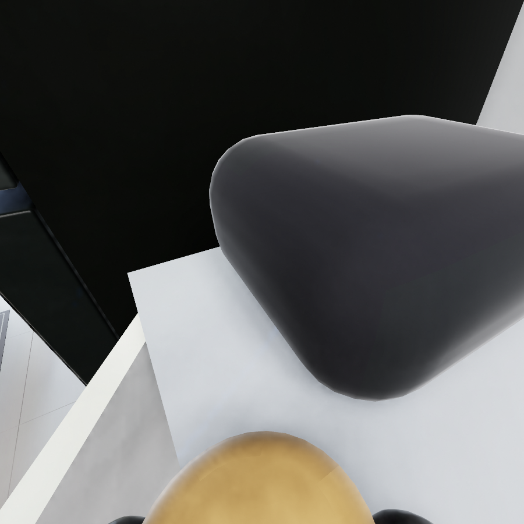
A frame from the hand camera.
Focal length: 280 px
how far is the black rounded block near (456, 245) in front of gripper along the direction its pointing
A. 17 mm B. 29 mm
A
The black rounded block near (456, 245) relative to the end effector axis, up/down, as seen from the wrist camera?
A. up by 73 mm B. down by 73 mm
A
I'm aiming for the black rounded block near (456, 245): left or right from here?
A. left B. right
B
